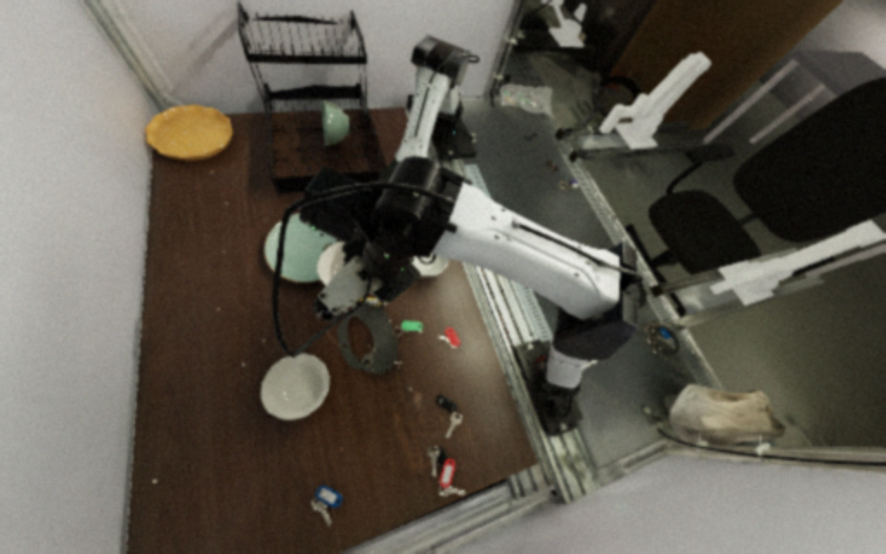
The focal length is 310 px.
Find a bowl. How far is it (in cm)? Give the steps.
Location: (291, 390)
Endpoints: (273, 365), (316, 408)
Apparent span = sqrt((316 - 273)**2 + (408 - 365)**2) = 61 px
Physical span ~ 11.5 cm
Distance from the camera = focal length * physical span / apparent span = 310 * 11.5 / 61 = 58.4 cm
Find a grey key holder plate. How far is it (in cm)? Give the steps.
Location: (385, 341)
Endpoints: (339, 344), (394, 331)
Apparent span = sqrt((394 - 339)**2 + (344 - 331)**2) = 57 px
Physical span ~ 12.1 cm
Distance from the camera = focal length * physical span / apparent span = 310 * 12.1 / 57 = 65.8 cm
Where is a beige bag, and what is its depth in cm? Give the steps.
Location: (727, 419)
Endpoints: (670, 414), (773, 414)
Apparent span = 773 - 670 = 103 px
Physical span ~ 19.8 cm
Distance from the camera = focal length * physical span / apparent span = 310 * 19.8 / 103 = 59.6 cm
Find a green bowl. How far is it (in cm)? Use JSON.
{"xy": [333, 127], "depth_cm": 83.8}
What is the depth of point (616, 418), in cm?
71.2
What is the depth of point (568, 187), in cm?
101.9
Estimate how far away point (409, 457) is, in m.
0.602
